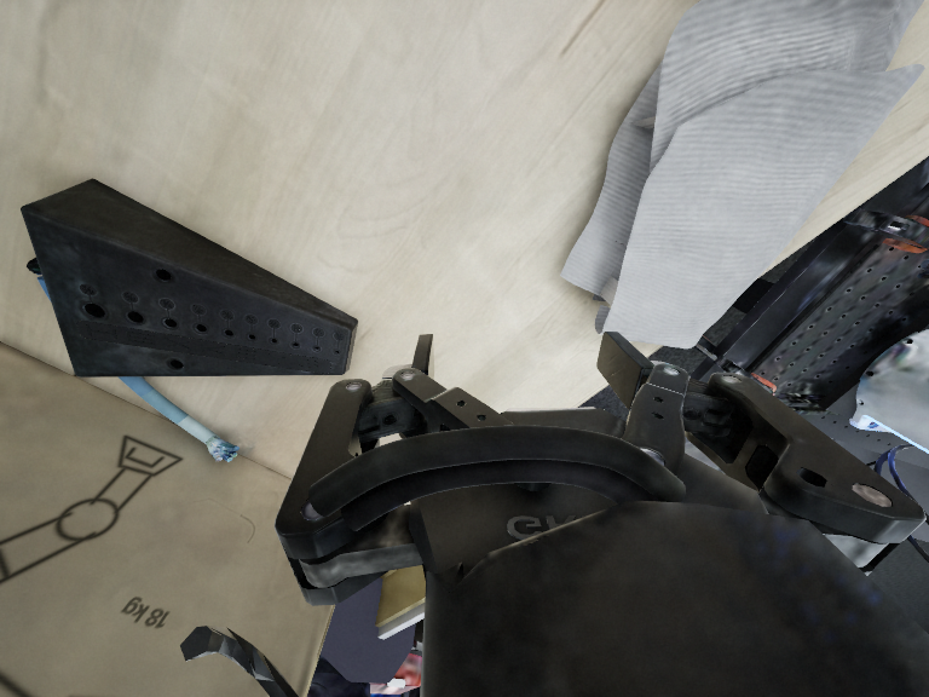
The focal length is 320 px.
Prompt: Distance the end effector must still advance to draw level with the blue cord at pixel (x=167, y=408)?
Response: Approx. 0.103 metres.

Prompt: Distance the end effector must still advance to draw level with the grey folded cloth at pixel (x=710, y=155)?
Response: Approx. 0.042 metres.

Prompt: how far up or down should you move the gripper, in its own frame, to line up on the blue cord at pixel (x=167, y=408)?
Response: You'd move 0.122 metres down.

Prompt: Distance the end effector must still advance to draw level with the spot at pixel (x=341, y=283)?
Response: Approx. 0.102 metres.

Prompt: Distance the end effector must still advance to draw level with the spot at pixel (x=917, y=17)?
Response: Approx. 0.084 metres.

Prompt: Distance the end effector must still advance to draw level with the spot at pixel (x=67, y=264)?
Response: Approx. 0.060 metres.

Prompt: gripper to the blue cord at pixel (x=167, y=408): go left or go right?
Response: Confirmed: left.

